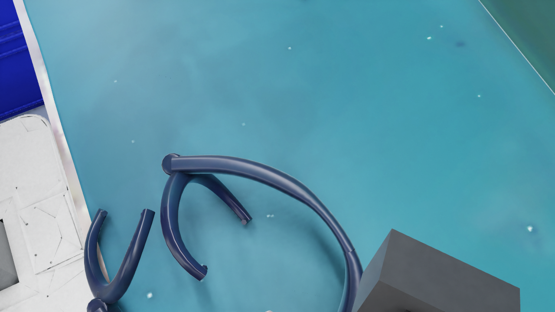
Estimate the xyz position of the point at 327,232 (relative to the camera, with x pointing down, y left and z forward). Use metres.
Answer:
(0.052, -0.034, 0.365)

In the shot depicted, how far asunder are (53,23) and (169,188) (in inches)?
9.45

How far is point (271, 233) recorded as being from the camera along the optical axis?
36.6 cm

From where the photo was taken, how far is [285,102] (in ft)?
1.35

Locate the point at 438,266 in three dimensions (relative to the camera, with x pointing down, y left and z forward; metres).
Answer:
(0.033, -0.048, 0.161)

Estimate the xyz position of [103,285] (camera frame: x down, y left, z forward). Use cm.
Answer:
(7.6, 10.1, 31.5)

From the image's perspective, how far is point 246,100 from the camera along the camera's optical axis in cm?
41.3

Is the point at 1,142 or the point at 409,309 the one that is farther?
the point at 1,142

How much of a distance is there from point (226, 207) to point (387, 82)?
156 millimetres

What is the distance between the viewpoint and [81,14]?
0.46m

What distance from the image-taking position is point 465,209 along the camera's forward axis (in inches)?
14.47

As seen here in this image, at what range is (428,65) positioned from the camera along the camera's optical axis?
42.0 cm

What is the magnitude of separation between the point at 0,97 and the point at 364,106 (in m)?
1.09

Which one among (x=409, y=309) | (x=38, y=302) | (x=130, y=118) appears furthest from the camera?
(x=38, y=302)

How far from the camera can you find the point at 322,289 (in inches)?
13.72

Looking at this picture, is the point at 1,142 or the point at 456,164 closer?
the point at 456,164

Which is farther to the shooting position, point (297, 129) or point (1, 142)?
point (1, 142)

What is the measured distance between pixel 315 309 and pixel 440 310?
203mm

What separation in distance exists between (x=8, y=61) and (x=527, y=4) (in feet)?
3.47

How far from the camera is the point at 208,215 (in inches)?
14.72

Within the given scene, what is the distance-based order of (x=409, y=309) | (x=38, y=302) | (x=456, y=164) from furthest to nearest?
(x=38, y=302), (x=456, y=164), (x=409, y=309)

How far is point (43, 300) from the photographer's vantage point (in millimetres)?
865

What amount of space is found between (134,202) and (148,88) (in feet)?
0.31
